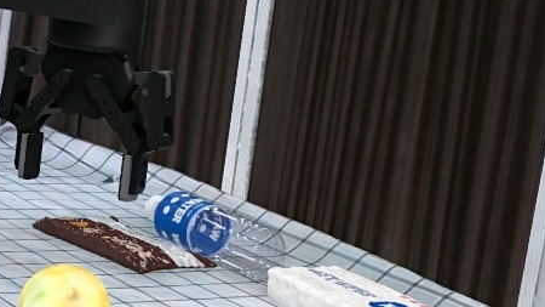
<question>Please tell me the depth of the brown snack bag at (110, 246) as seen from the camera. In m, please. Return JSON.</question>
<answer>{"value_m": 1.41}</answer>
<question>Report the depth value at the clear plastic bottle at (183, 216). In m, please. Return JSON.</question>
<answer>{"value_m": 1.49}</answer>
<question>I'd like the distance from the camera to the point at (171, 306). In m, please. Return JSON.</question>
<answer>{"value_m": 1.28}</answer>
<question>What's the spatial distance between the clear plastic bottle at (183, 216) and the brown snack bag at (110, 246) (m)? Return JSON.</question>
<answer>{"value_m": 0.11}</answer>
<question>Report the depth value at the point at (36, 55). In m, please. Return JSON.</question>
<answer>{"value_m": 1.06}</answer>
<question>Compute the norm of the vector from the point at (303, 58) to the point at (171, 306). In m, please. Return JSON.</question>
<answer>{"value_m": 0.52}</answer>
